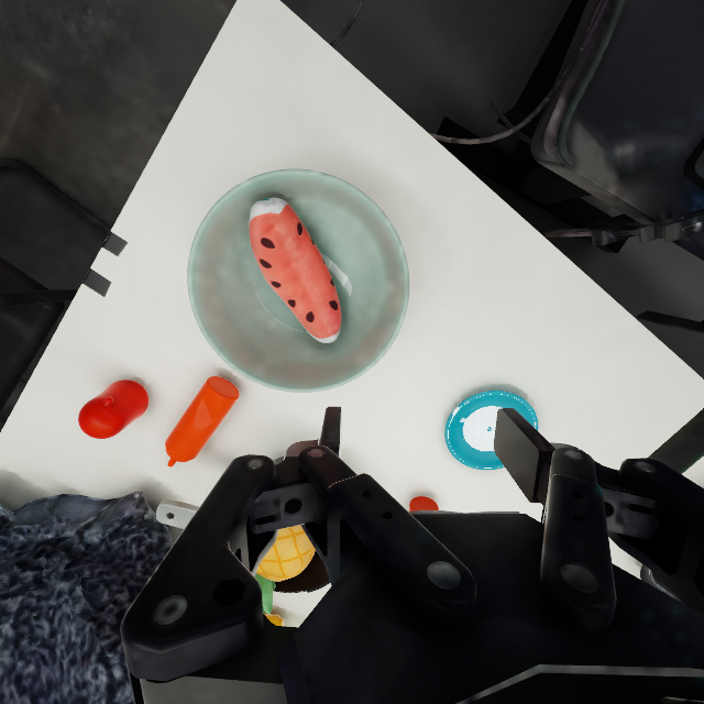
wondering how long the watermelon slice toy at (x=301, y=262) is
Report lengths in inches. Looks like 5.0 inches.
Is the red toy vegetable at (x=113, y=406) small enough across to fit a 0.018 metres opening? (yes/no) no
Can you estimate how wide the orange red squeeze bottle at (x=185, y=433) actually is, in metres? About 0.036 metres across.
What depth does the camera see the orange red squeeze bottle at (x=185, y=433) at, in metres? Roughly 0.370 metres from the viewpoint.
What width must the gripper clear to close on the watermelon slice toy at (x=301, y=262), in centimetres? Something like 5.0 centimetres.
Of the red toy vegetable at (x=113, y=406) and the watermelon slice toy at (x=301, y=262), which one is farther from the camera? The red toy vegetable is the more distant one.
